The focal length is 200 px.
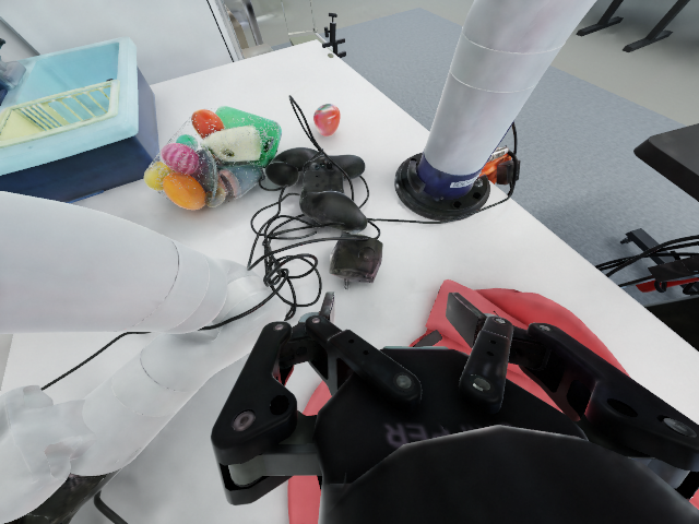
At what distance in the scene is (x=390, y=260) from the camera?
307mm

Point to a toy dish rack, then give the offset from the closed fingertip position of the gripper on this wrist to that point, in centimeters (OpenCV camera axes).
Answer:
(21, 126), offset (-59.9, -26.3, 18.2)

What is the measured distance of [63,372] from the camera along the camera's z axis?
0.845 feet

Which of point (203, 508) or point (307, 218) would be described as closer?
point (203, 508)

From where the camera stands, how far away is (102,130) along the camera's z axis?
31.2 centimetres

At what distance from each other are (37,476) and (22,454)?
0.019 m

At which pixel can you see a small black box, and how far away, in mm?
[362, 269], 247 mm

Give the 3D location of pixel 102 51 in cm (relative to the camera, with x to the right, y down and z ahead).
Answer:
(-57.6, -48.9, 47.3)

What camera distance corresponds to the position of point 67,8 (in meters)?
0.488

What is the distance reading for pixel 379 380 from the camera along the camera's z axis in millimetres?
69

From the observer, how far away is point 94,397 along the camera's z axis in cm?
18.2

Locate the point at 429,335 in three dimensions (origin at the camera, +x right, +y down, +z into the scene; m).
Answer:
(0.097, 0.089, 0.247)

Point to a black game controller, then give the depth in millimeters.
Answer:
[331, 204], 292 millimeters

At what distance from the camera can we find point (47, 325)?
93 millimetres

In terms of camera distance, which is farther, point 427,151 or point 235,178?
point 235,178

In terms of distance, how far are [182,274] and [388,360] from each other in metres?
0.146

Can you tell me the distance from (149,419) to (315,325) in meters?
0.222

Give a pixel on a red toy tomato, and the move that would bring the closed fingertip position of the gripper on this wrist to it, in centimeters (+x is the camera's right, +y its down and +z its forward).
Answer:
[324,123], offset (-8.2, -31.0, 24.6)

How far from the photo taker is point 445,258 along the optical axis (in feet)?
0.999

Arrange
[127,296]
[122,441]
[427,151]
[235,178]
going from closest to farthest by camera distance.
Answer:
[127,296] → [122,441] → [427,151] → [235,178]

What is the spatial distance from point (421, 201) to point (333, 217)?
147mm
